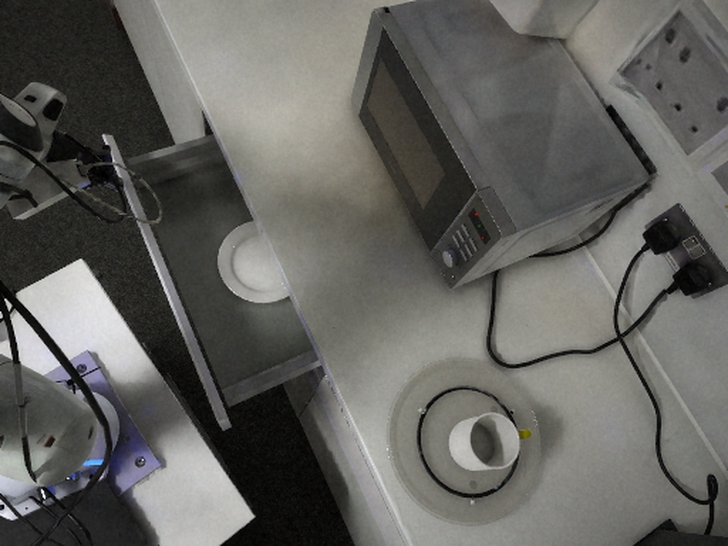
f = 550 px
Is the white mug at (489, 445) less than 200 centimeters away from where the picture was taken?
yes

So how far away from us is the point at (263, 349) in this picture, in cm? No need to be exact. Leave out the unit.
113

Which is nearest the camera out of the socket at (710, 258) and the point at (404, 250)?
socket at (710, 258)

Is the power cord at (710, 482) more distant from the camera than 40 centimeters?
yes

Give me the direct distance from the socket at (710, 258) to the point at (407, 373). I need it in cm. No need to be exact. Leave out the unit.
51

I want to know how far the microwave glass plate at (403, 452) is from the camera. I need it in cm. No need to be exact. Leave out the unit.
90

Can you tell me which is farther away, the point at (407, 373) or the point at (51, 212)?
point at (51, 212)

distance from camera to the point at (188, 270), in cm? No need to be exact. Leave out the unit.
116

